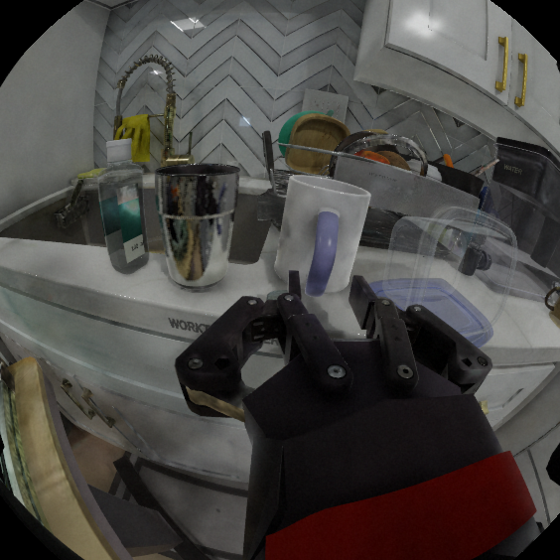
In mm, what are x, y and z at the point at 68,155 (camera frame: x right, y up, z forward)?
(-744, 444, 544)

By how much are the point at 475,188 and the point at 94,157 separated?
1.173 metres

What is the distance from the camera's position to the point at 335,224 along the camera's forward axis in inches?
6.71

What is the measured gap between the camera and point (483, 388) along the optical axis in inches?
9.69

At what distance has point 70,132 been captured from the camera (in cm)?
51.5

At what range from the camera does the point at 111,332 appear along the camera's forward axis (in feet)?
0.769

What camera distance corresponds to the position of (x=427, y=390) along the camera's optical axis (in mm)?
70

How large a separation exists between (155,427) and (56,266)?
1.265 ft

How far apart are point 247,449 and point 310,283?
39.8 cm

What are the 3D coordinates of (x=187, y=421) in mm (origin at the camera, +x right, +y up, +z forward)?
(-159, -237, 342)

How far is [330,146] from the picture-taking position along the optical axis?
48.4 cm

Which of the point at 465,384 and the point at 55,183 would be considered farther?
the point at 55,183

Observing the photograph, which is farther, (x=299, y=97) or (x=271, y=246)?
(x=299, y=97)

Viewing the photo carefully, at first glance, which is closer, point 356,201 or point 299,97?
point 356,201

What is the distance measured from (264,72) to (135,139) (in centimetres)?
42.7

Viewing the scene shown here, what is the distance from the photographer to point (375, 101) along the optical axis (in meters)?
0.555

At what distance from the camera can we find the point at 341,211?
0.613ft
